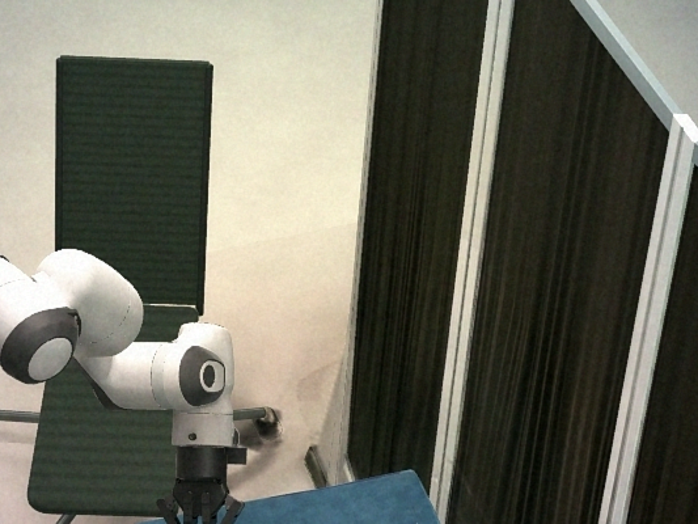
Is the point at (153,225) nearer the camera than the point at (544,21), or is it the reverse? Answer: The point at (544,21)
Need depth of the point at (658,254) from the camera. Use centimetres. No need to be exact. Write numbers in words. Answer: Three hundred twenty-three centimetres
Quick one: depth of the point at (119,315), in centimetres? No need to be exact. Write numbers in words. Answer: Three hundred thirty-nine centimetres
Which is closer to where the photo was taken from, the point at (182,109) or the point at (500,431)? Answer: The point at (500,431)
Give me the depth of the point at (578,49). Use centimetres. No need to be exact. Write numbers in words. Answer: Three hundred thirty-five centimetres
How long would a straight line from the point at (182,109) to the point at (500,431) be, in centimetres? No need to be exact. Write numbers in words. Answer: Ninety-seven centimetres
What's the distance between the point at (544,21) and the point at (153,225), in centimetres? No need to be exact. Write numbers in words. Answer: One hundred thirty-seven centimetres
